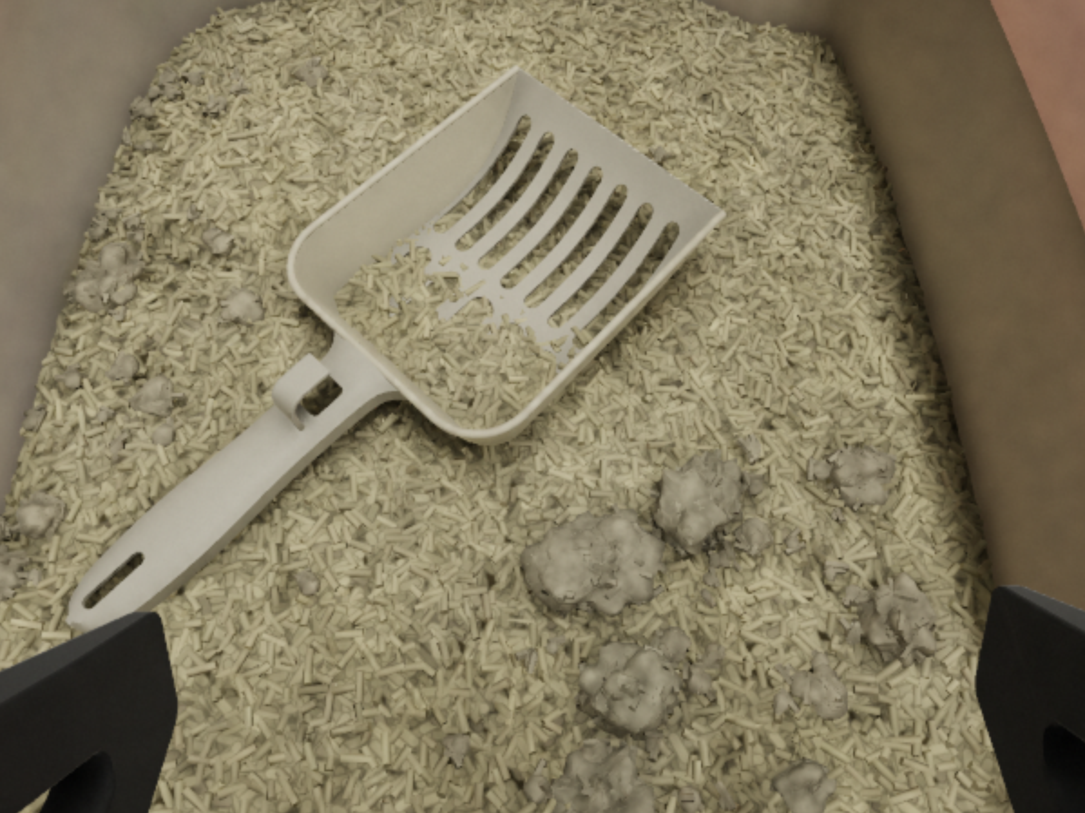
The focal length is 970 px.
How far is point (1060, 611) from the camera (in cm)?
9.2
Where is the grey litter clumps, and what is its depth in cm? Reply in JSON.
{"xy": [560, 569], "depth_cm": 26.4}
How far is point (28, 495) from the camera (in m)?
0.290
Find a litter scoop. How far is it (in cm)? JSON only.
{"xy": [259, 455], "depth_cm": 27.9}
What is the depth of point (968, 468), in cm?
29.5
